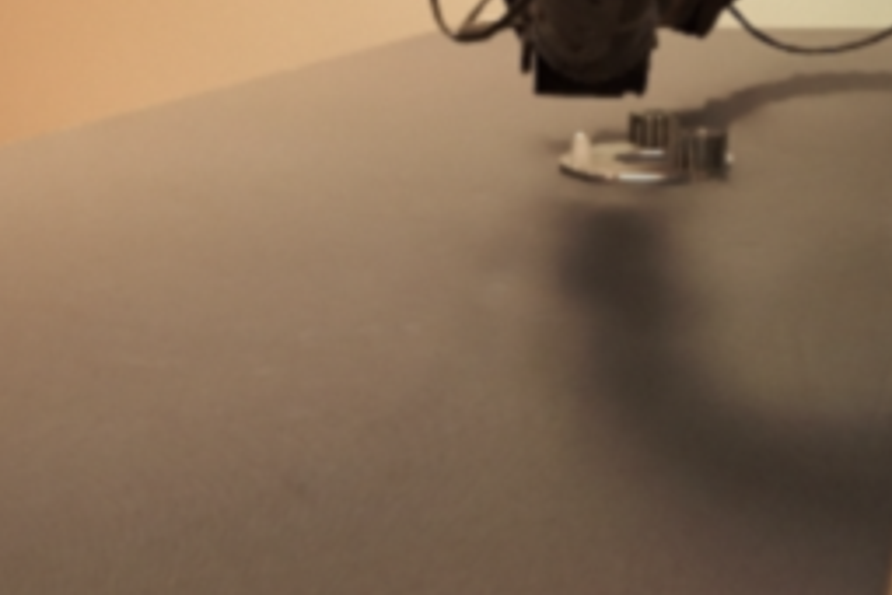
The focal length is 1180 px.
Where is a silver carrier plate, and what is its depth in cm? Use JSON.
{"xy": [610, 162], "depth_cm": 94.0}
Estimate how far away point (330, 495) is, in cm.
44.7
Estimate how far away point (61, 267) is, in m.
0.752
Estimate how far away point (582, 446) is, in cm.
47.7
